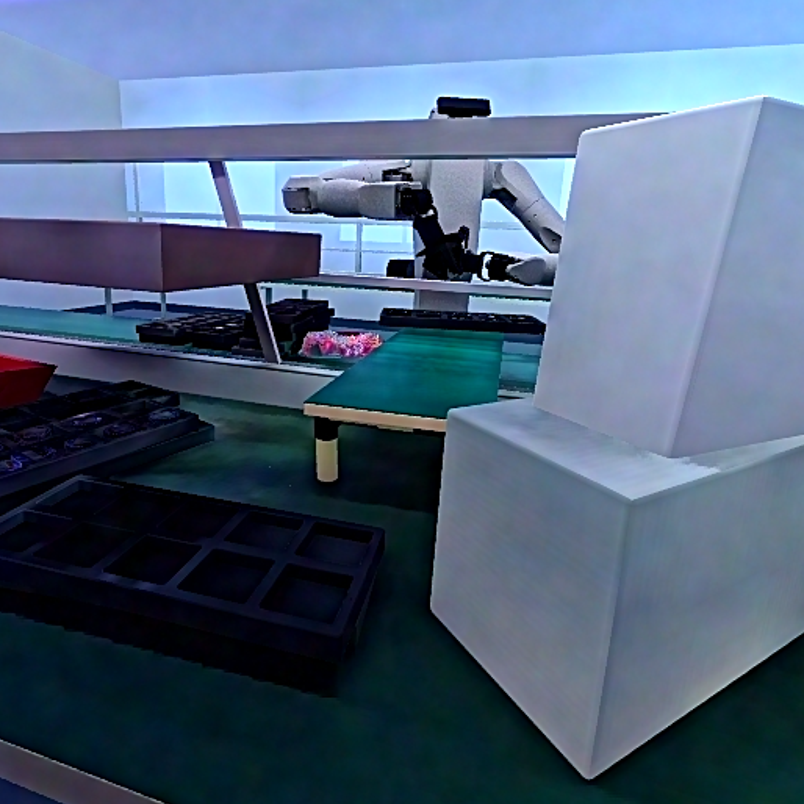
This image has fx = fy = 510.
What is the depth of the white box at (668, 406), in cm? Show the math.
Physical span: about 42.6 cm
Endpoints: (570, 763), (754, 96)
Apparent span = sqrt((754 - 570)^2 + (763 - 96)^2) = 692 px
Depth = focal length * physical span / apparent span = 510 * 42.6 / 692 = 31.4 cm
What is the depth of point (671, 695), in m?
0.355
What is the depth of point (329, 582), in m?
0.445
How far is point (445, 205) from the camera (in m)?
1.727
